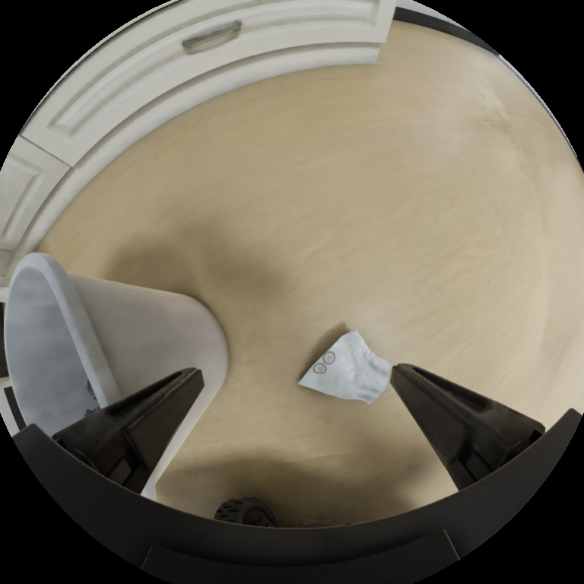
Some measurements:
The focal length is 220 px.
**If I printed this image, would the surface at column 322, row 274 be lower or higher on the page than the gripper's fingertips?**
higher

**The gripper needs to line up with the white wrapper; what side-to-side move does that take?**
right by 6.6 centimetres

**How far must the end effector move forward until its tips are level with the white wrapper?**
16.1 centimetres

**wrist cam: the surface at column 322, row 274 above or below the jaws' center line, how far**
up by 3.7 centimetres

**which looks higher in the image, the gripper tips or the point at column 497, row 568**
the gripper tips

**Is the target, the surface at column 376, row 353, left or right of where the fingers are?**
right

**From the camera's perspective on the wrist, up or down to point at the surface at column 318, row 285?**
up

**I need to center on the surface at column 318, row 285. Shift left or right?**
right

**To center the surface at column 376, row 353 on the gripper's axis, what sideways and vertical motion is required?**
right by 11.9 centimetres, down by 7.5 centimetres

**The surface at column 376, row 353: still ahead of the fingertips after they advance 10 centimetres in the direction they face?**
yes

